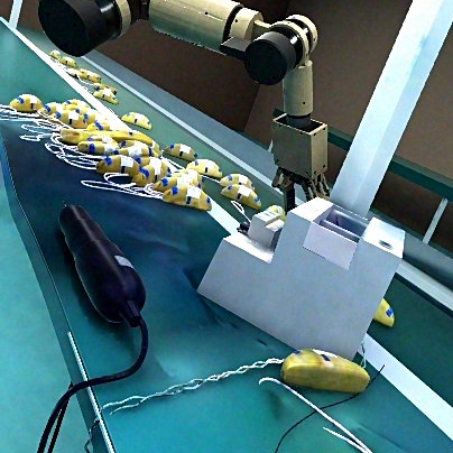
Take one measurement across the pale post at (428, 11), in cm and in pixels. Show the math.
Physical span: about 5.5 cm
Endpoints: (411, 4), (451, 22)
Apparent span = sqrt((451 - 411)^2 + (22 - 4)^2) = 44 px
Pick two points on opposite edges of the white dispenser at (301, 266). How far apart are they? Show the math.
Physical span: about 18.8 cm
Endpoints: (234, 233), (379, 304)
Apparent span = sqrt((379 - 234)^2 + (304 - 233)^2) = 161 px
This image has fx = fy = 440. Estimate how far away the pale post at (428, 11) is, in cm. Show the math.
Distance from the camera = focal length * physical span / apparent span = 440 * 5.5 / 44 = 55.0 cm
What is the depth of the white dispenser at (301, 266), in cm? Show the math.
Distance from the camera = focal length * physical span / apparent span = 440 * 18.8 / 161 = 51.4 cm
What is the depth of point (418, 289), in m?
0.83
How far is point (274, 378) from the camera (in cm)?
42.1
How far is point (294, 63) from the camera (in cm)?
54.9
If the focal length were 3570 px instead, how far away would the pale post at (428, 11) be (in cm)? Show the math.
Distance from the camera = focal length * physical span / apparent span = 3570 * 5.5 / 44 = 446.2 cm
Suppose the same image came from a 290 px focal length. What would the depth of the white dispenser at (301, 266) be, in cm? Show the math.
Distance from the camera = focal length * physical span / apparent span = 290 * 18.8 / 161 = 33.9 cm
